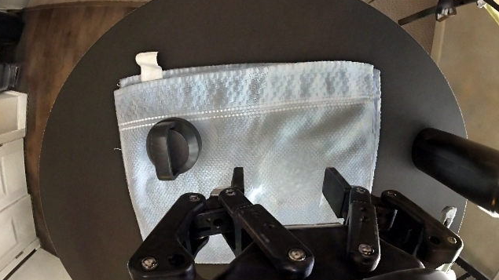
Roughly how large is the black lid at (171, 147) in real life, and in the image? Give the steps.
True size ≈ 7.7 cm
Edge pixels: (148, 158), (200, 135)
Size in pixels = √((200 − 148)² + (158 − 135)²) = 57 px
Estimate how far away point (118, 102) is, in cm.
31.8
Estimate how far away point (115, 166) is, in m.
0.36
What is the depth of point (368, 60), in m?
0.30
